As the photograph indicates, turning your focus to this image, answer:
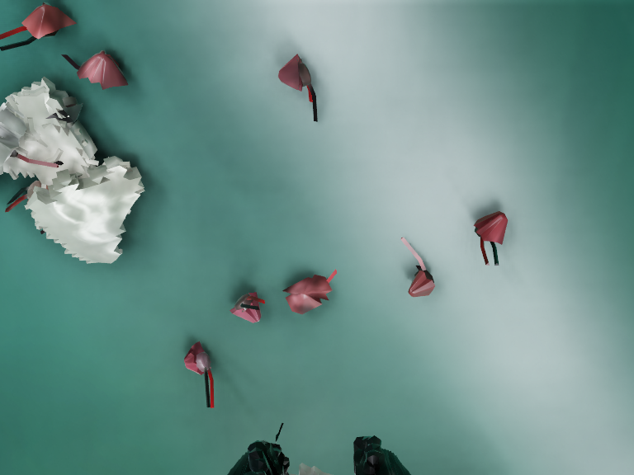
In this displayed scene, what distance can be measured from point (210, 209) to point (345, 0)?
0.151 ft

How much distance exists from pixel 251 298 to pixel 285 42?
48 millimetres

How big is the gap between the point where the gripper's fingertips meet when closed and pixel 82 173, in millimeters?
72

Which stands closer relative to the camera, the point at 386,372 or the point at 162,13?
the point at 162,13

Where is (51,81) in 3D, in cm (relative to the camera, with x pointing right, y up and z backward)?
(-4.6, 2.7, -13.3)

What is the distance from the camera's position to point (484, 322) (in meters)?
0.15

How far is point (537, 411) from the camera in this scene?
16.6cm

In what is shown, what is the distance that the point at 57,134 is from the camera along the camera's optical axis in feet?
0.43

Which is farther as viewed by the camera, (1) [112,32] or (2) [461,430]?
(2) [461,430]

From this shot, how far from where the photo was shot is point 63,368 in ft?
0.54

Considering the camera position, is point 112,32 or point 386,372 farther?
point 386,372

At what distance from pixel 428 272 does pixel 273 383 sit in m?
0.04

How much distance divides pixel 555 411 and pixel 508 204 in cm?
5.2

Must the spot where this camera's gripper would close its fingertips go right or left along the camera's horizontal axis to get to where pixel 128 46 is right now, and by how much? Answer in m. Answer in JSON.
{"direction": "left", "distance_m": 0.032}

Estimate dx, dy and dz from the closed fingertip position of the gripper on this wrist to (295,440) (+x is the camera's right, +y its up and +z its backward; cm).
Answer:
(-0.5, -1.5, -7.6)

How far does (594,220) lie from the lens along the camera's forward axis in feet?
0.47

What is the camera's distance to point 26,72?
0.13 m

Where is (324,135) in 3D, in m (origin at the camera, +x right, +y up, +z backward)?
(0.001, 0.018, -0.137)

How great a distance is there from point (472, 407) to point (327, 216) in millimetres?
56

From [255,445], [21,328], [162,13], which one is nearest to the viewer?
[255,445]

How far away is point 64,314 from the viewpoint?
157 millimetres

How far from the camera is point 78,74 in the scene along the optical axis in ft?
0.42

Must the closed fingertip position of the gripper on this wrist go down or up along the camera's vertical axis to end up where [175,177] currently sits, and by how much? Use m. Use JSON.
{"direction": "up", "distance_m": 0.042}

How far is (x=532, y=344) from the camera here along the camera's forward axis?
15.8cm

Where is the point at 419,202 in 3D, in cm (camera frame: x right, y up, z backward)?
(1.9, 0.7, -14.3)

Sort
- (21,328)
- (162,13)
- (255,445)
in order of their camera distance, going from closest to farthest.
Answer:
(255,445) → (162,13) → (21,328)

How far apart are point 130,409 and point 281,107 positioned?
78 millimetres
